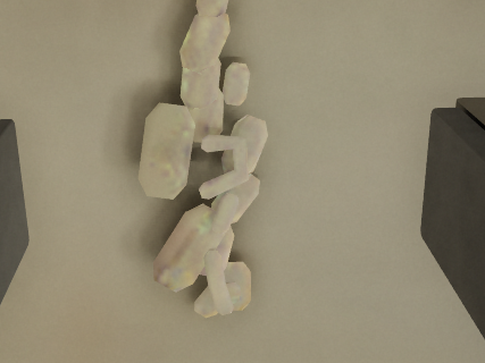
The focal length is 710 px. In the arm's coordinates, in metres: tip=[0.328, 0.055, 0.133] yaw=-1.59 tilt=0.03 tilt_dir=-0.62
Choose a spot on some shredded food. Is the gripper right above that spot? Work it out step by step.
Shredded food: at (161, 154)
Spot straight below the gripper: (212, 97)
Error right in the image ~ -0.010 m
Error up in the image ~ -0.009 m
Image right, in the arm's axes = (cos(yaw), sin(yaw)) = (cos(-1.59), sin(-1.59)) = (-0.019, -1.000)
Image up, in the arm's axes = (-sin(yaw), cos(yaw)) = (1.000, -0.019)
Move = error right * image right + error up * image up = -0.010 * (-0.019, -1.000) + (-0.009) * (1.000, -0.019) = (-0.009, 0.010) m
New position = tip + move = (0.328, 0.055) + (-0.009, 0.010) = (0.319, 0.065) m
Distance to move = sqrt((-0.009)**2 + 0.010**2) = 0.013 m
Lined up (within 0.02 m)? 0.013 < 0.02, so yes
